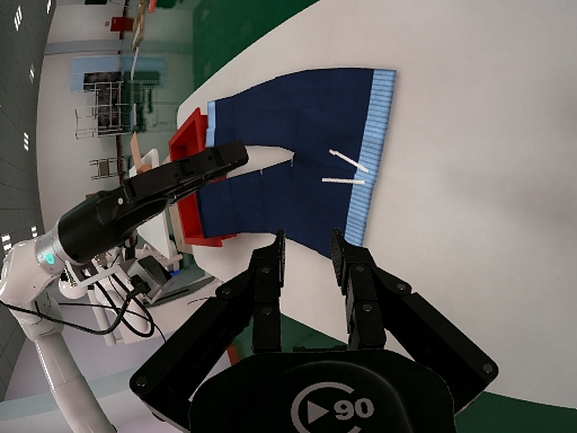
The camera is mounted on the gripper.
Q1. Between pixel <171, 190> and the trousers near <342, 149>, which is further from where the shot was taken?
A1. The trousers near <342, 149>.

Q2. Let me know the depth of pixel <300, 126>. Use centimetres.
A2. 40.4 cm.

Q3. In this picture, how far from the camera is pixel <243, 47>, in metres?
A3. 1.650 m.

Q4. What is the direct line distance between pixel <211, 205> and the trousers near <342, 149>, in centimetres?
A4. 34.6 cm.

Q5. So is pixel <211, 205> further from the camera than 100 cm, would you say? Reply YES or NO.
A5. NO.

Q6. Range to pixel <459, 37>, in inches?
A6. 7.9 in.

